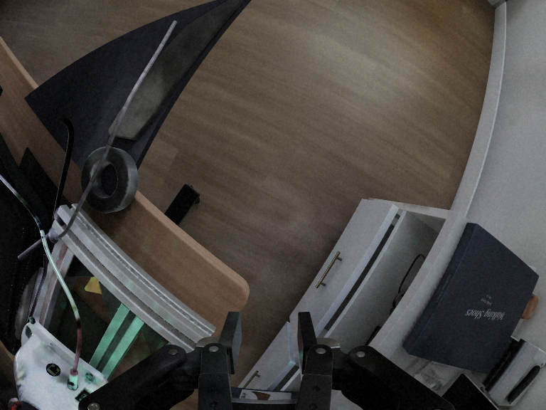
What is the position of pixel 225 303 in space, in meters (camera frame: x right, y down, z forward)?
(-0.059, 0.122, 0.297)

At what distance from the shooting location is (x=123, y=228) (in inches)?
11.47

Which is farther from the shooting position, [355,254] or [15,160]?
[355,254]

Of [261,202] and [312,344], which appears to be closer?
[312,344]

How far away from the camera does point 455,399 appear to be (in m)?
0.352

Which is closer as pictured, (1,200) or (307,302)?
(1,200)

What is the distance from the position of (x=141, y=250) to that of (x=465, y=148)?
133.6 centimetres

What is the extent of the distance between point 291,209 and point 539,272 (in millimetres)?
922

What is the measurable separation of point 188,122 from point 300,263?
0.739 metres

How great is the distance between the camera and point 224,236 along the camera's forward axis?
1017 millimetres

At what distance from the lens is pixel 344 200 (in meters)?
1.003

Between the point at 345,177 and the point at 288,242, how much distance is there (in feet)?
1.134

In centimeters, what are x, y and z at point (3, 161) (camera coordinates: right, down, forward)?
(-45.9, -7.3, 25.9)

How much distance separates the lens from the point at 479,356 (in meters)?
0.371

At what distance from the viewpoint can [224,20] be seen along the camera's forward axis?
10.32 inches

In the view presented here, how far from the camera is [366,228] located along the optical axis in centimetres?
71.5

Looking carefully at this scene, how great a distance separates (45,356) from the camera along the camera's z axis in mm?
221
